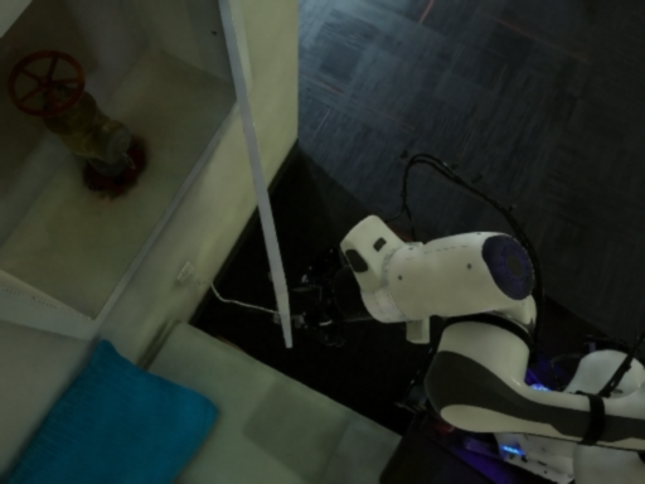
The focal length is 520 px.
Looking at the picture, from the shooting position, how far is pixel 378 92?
7.718 ft

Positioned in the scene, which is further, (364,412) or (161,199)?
(364,412)

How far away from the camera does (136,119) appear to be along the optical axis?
1.278 m

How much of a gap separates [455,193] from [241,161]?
3.405 feet

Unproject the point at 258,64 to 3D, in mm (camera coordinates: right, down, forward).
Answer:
(-168, -467, 1360)

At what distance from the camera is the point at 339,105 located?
2.325 metres

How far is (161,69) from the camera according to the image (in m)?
1.319

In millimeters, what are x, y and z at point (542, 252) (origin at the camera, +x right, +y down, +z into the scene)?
(928, 45, 2177)

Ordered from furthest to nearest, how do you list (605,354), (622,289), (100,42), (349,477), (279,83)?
(622,289) → (279,83) → (349,477) → (100,42) → (605,354)

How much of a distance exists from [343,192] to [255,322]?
660 mm

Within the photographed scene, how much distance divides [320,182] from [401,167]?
0.361 m

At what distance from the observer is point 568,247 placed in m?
2.189

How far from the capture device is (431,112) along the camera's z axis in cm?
233.7

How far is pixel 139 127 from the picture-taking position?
4.171 ft

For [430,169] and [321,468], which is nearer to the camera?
[321,468]

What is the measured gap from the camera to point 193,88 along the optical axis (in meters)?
1.308

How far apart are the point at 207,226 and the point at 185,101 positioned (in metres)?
0.427
